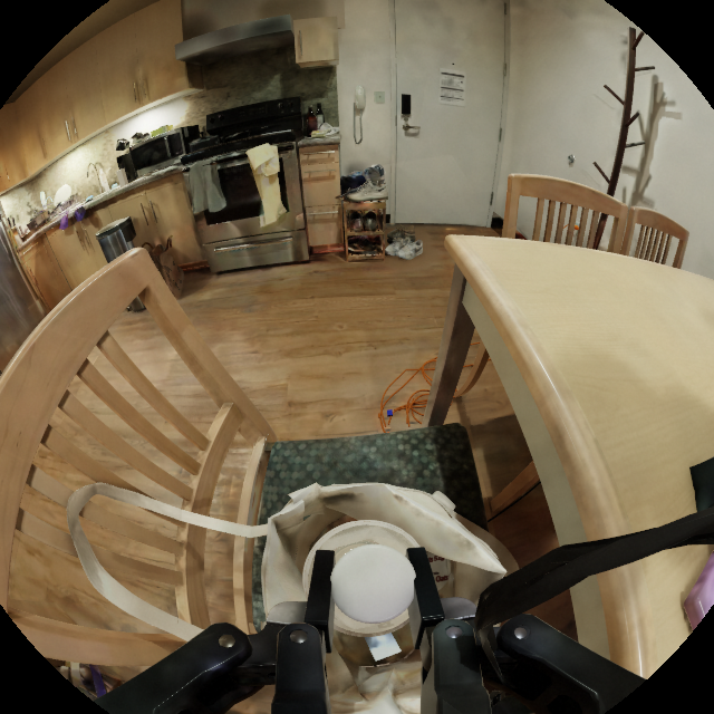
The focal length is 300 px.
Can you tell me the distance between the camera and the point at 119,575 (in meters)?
0.62

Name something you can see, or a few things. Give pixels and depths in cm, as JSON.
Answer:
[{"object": "chair", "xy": [528, 181], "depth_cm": 56.8}]

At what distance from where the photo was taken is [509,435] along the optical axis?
1030mm

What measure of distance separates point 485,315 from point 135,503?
0.56 metres

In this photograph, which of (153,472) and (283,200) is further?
(283,200)

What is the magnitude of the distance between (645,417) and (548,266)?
30.7 cm

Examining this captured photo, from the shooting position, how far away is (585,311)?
33.2 cm

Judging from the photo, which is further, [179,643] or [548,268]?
[548,268]

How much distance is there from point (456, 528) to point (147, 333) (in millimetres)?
1966

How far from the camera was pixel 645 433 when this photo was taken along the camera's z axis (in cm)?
19.5

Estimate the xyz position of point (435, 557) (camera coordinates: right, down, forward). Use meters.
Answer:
(0.105, 0.267, 0.327)

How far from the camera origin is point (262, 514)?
1.488 ft

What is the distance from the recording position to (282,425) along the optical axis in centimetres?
110.9

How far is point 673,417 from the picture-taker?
0.20m

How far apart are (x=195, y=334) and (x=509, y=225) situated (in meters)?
0.72

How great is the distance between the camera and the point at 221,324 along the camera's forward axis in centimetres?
157.1

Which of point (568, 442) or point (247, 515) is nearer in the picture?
point (568, 442)

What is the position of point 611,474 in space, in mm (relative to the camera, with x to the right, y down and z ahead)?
(218, 101, 176)
